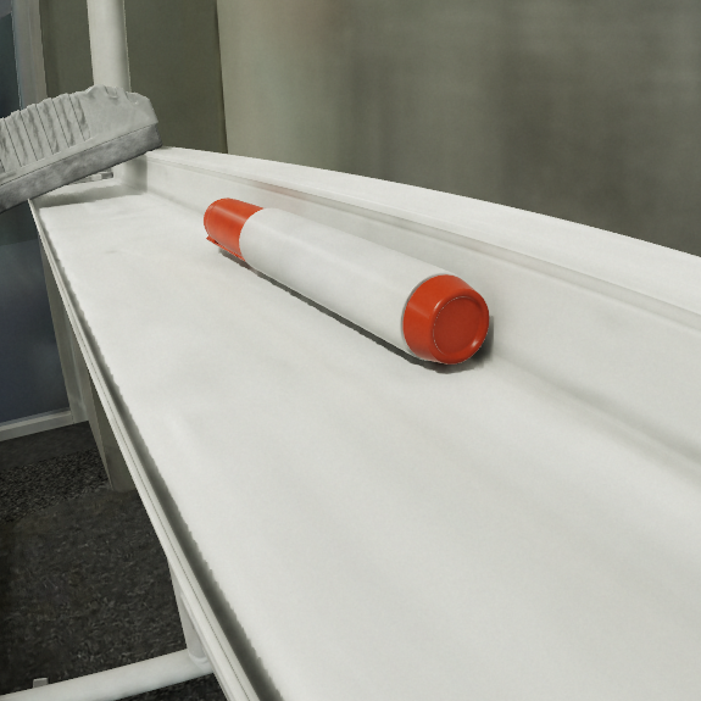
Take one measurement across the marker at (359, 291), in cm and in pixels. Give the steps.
Physical size ≈ 1.8 cm
Endpoints: (346, 318), (382, 246)
Size in pixels = √((382 − 346)² + (318 − 246)²) = 80 px
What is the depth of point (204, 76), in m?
1.106
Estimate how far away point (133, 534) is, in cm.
120.2
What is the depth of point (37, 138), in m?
0.364
